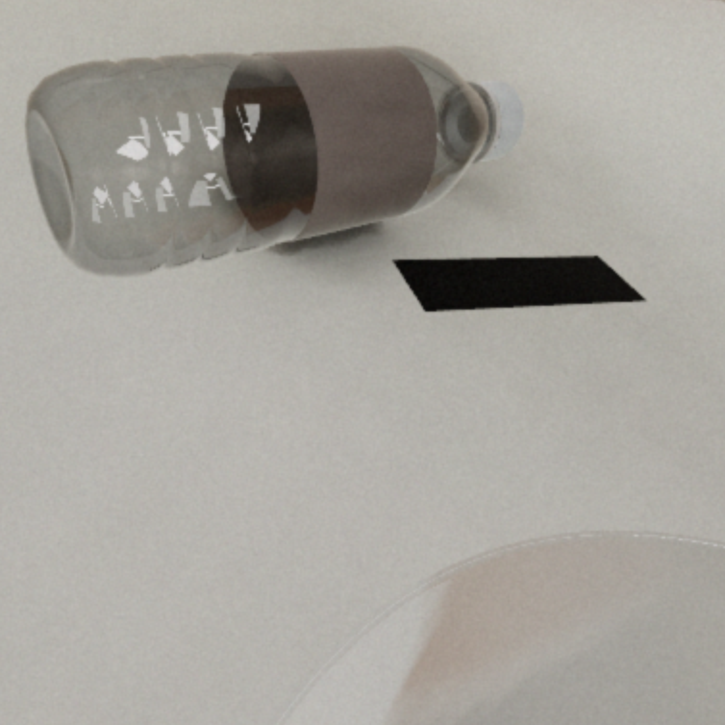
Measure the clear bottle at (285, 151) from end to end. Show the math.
Real span: about 15.9 cm
Edges: (32, 177), (499, 130)
Span in pixels = sqrt((499 - 32)^2 + (177 - 130)^2) = 469 px
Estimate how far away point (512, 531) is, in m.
0.137
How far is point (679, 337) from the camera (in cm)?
20.3
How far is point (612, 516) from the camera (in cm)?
14.4
